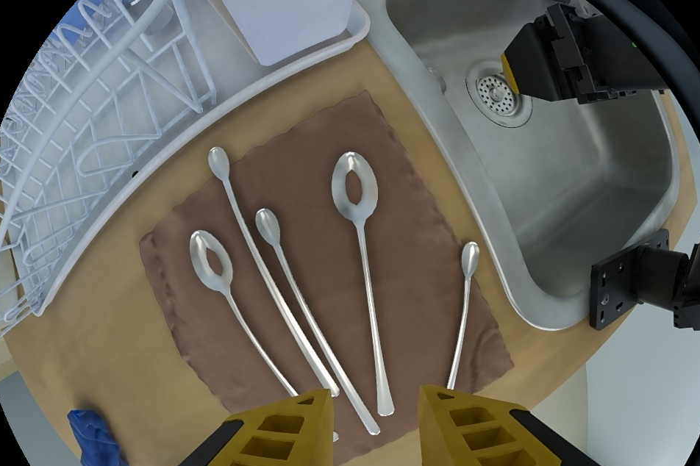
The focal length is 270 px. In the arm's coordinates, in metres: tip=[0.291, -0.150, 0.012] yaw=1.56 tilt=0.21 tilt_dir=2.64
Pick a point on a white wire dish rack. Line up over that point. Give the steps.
White wire dish rack: pixel (163, 80)
Going straight down, the gripper lands at: (357, 310)
Error right in the picture ≈ -0.086 m
Error up in the picture ≈ 0.126 m
Picture right, in the arm's axes = (cos(yaw), sin(yaw)) = (cos(1.56), sin(1.56)) = (0.011, 1.000)
Picture up, in the arm's axes = (-sin(yaw), cos(yaw)) = (-1.000, 0.011)
Move = error right × picture right + error up × picture up = -0.086 × (0.011, 1.000) + 0.126 × (-1.000, 0.011) = (-0.127, -0.085) m
Target = tip + move = (0.291, -0.150) + (-0.127, -0.085) = (0.164, -0.235) m
Distance to move = √((-0.127)² + (-0.085)²) = 0.153 m
Lined up to begin with (within 0.02 m)? 0.153 ≥ 0.02, so no
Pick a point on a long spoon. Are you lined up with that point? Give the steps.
Long spoon: pixel (340, 167)
Going straight down, the gripper lands at: (357, 310)
Error right in the picture ≈ -0.008 m
Error up in the picture ≈ 0.093 m
Picture right, in the arm's axes = (cos(yaw), sin(yaw)) = (cos(1.56), sin(1.56)) = (0.011, 1.000)
Picture up, in the arm's axes = (-sin(yaw), cos(yaw)) = (-1.000, 0.011)
Move = error right × picture right + error up × picture up = -0.008 × (0.011, 1.000) + 0.093 × (-1.000, 0.011) = (-0.093, -0.007) m
Target = tip + move = (0.291, -0.150) + (-0.093, -0.007) = (0.198, -0.157) m
Distance to move = √((-0.093)² + (-0.007)²) = 0.093 m
Lined up (within 0.02 m)? 0.093 ≥ 0.02, so no
